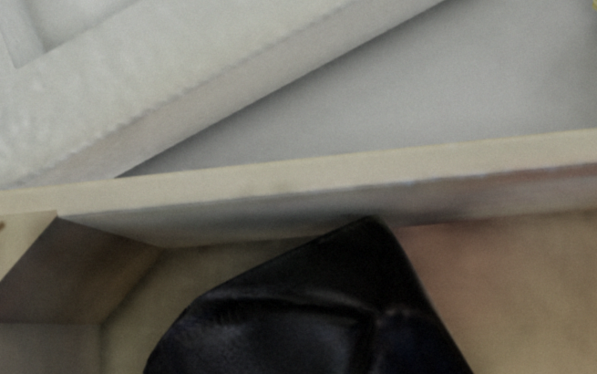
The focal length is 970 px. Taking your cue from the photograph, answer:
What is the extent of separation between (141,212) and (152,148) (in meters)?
0.056

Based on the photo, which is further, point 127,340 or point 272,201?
point 127,340

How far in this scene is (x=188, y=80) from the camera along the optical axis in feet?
0.575

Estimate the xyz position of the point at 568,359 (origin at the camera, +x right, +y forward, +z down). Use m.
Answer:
(0.050, 0.180, 0.032)

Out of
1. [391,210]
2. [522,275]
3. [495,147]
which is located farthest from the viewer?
[522,275]

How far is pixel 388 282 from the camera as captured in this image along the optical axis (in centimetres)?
15.0

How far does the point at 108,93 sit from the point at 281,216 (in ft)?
0.141

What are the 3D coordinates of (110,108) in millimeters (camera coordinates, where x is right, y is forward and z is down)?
(-34, 177, -14)

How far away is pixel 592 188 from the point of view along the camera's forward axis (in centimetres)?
15.4

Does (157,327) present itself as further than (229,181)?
Yes

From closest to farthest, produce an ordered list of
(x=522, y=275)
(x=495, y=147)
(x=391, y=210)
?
(x=495, y=147), (x=391, y=210), (x=522, y=275)

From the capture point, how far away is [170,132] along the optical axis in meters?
0.192

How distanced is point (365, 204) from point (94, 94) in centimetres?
5.8

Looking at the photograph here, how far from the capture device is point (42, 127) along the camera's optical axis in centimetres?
17.8

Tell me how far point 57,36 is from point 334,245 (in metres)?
0.080

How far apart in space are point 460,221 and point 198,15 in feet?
0.205

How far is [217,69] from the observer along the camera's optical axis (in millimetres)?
175

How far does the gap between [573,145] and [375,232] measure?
4.0 cm

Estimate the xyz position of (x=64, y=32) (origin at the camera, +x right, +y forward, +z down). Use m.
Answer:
(-0.048, 0.198, -0.032)

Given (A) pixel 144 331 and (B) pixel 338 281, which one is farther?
(A) pixel 144 331

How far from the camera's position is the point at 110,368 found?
19.3 centimetres

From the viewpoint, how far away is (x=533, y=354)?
0.595 ft

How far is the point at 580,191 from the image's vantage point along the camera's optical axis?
0.156 m
